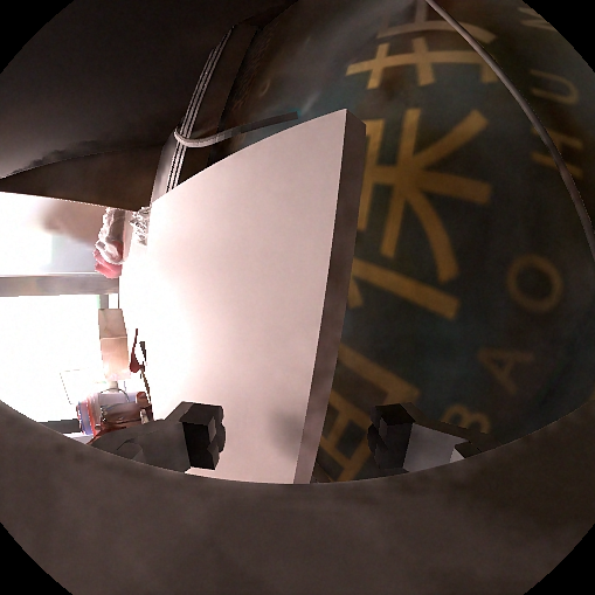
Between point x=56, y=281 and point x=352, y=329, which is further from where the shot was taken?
Point x=56, y=281.
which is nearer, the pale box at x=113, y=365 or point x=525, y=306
Point x=525, y=306.
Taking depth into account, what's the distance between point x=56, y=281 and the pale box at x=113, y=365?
54.6 cm.
